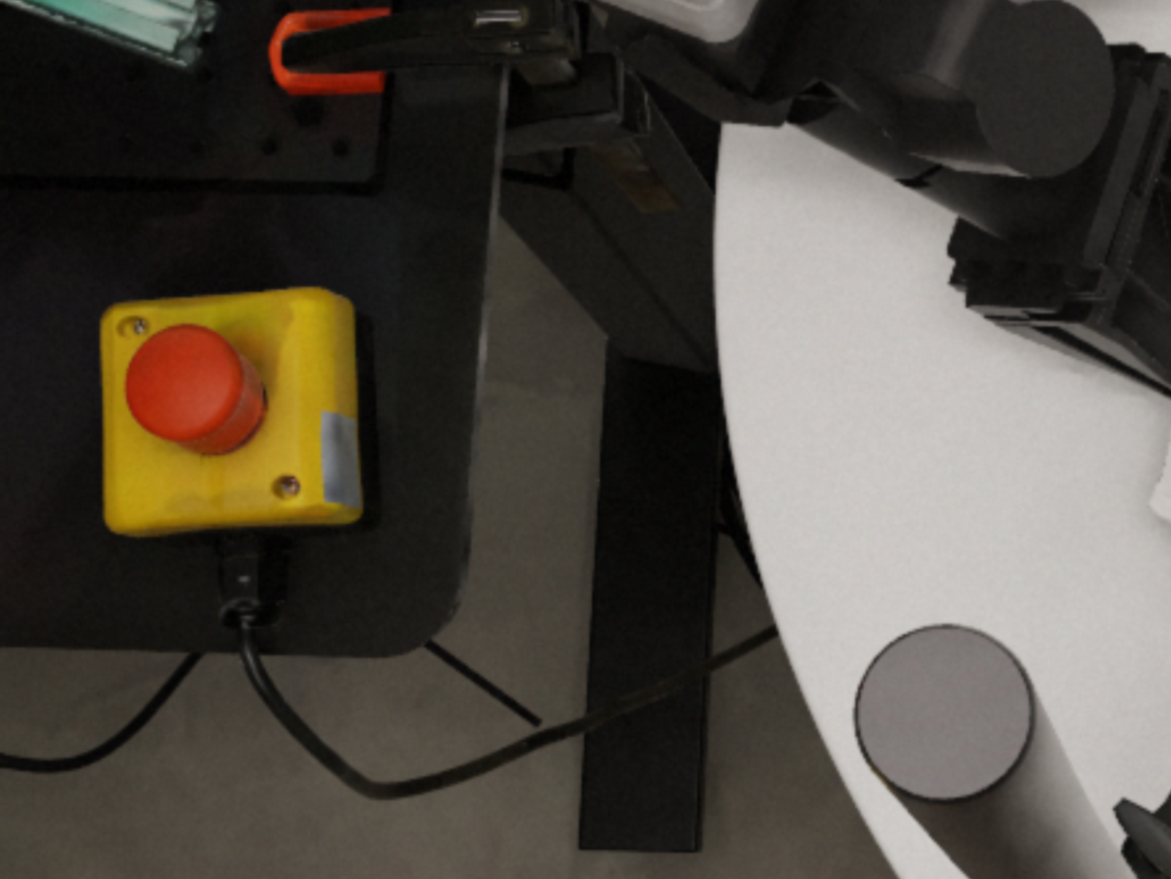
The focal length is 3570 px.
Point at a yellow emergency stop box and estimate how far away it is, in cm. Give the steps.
Position in the image: (193, 398)
Edge pixels: (132, 356), (257, 419)
Apparent size = √((257 − 132)² + (419 − 356)²) = 140 px
Physical size ≈ 4.5 cm
Depth = focal length × physical size / apparent size = 3570 × 4.5 / 140 = 114.8 cm
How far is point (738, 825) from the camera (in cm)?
200.3
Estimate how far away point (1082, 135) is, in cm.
114.3
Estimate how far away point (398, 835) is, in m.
2.016
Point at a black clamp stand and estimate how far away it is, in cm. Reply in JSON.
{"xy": [959, 722], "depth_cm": 52.9}
